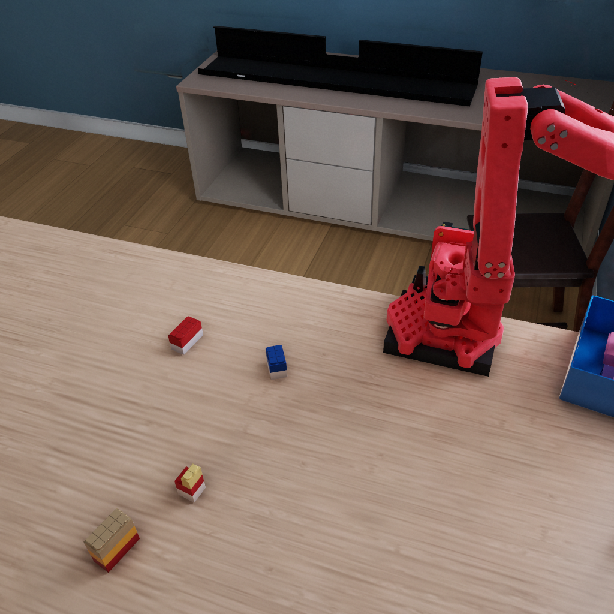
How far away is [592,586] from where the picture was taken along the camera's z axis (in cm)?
45.4

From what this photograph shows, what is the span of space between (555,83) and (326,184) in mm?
695

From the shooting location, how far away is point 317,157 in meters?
1.880

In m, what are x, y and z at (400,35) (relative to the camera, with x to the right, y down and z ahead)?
(0.278, -0.803, 1.926)

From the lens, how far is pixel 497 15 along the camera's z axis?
1802mm

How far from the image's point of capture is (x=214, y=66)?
1.967 m

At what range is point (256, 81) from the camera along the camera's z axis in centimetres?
188.3

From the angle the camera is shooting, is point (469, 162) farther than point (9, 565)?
Yes

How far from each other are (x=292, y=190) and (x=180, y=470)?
153.4cm

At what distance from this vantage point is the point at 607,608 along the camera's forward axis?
0.443 meters

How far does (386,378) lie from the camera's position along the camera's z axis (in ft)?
1.973

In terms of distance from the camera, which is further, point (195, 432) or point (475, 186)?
point (475, 186)

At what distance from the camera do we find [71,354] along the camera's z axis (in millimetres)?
637

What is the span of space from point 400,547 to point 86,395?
311 millimetres

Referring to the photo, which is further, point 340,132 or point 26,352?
point 340,132

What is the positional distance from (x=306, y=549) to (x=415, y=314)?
0.818 ft

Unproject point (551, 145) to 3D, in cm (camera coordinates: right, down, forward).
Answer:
(16.4, -10.8, 43.6)
